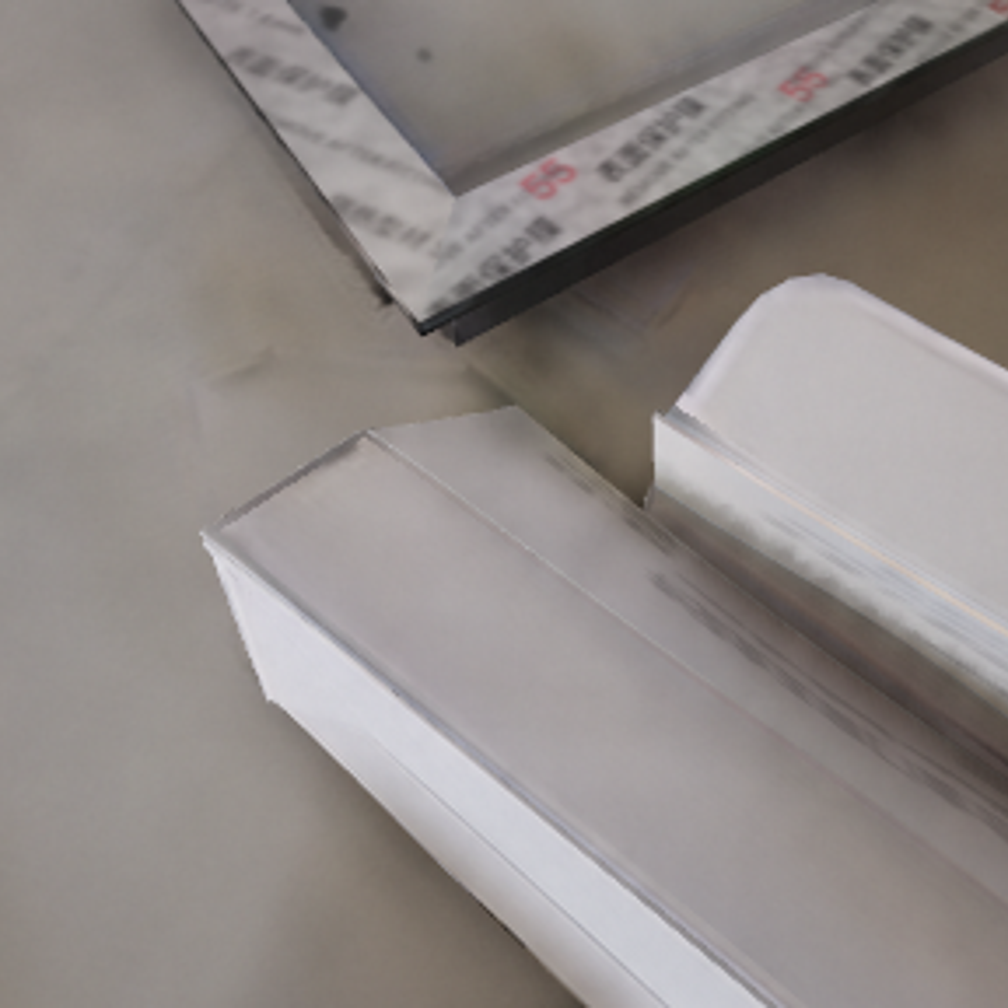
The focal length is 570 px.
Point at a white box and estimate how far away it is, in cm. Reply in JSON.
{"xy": [712, 848], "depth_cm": 9.3}
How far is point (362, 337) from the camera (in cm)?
24.9
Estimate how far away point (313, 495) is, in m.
0.119
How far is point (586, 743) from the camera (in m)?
0.100
